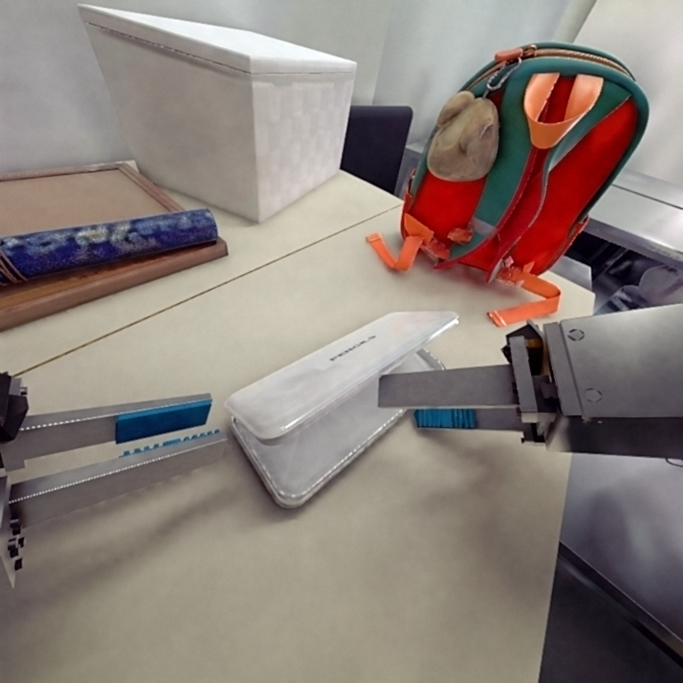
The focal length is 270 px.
From the viewpoint of this photo, the blue patterned roll at <140, 233> is 281 mm away.
The range from the camera to the large white lidded box at <207, 100> is 334 mm.
The depth at the surface at <372, 173> is 943 mm.
distance from the large white lidded box at <207, 100> to the blue patterned roll at <140, 233> is roughly 198 mm
The depth at the surface at <196, 678> is 137 mm.
From the viewpoint of this photo, the surface at <173, 390> is 231 mm away.
Measured from the camera, the farther of the surface at <388, 13> and the surface at <586, 510> is the surface at <586, 510>.
